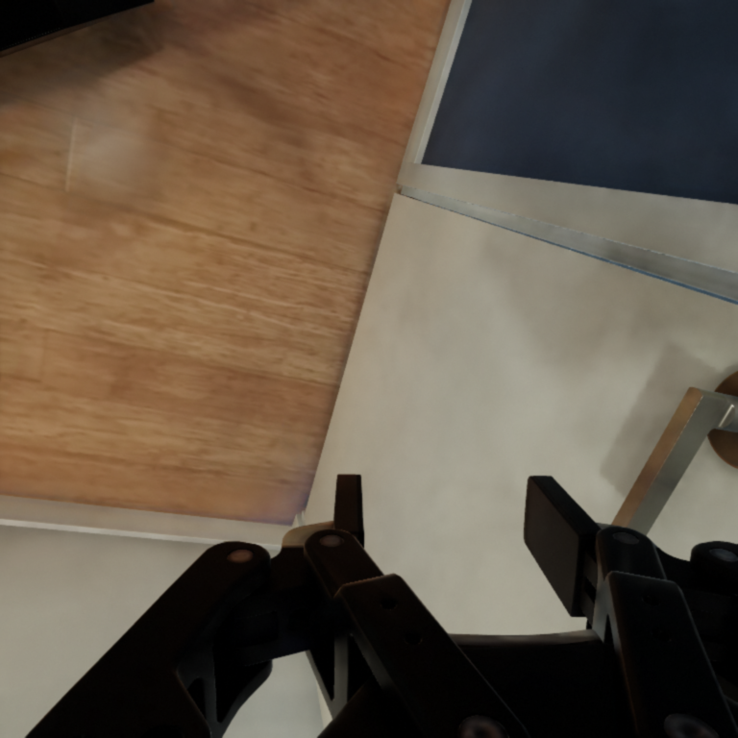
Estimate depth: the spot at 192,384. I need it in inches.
48.2 inches.

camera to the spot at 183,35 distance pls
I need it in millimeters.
978 millimeters.

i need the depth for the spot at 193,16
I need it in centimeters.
97.1 centimeters.

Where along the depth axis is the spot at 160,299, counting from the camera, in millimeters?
1140 millimeters.

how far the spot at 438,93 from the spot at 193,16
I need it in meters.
0.457 meters.

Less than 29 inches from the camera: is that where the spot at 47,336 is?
No.

